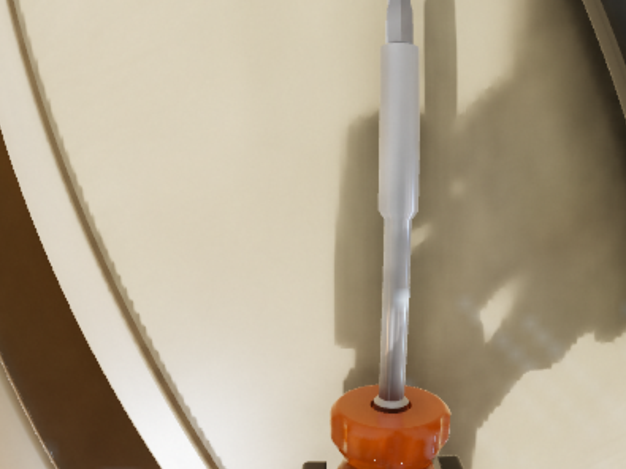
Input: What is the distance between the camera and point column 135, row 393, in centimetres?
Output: 14.7
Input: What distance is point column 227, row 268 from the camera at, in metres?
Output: 0.144
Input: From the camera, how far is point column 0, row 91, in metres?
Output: 0.140
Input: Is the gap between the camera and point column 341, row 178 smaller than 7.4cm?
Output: No.
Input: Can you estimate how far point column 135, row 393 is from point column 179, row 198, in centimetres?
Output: 6.6
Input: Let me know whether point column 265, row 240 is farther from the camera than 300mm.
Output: No.
